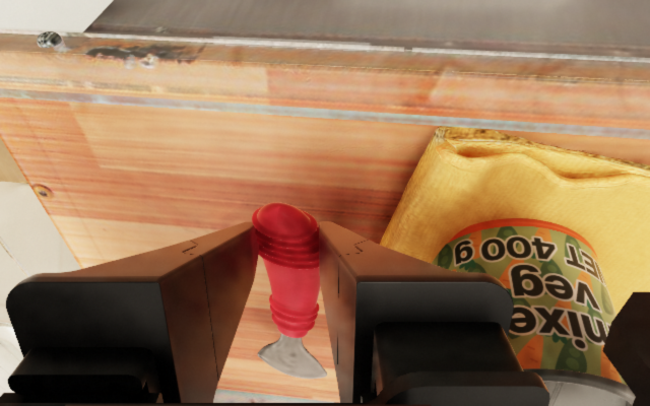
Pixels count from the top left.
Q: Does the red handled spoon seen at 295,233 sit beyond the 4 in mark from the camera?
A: Yes
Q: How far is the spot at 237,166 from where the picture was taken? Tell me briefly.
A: Its depth is about 7 in.
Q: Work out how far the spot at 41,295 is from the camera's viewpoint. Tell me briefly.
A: Approximately 3 in.
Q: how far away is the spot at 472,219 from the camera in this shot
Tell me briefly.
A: Maybe 7 in.
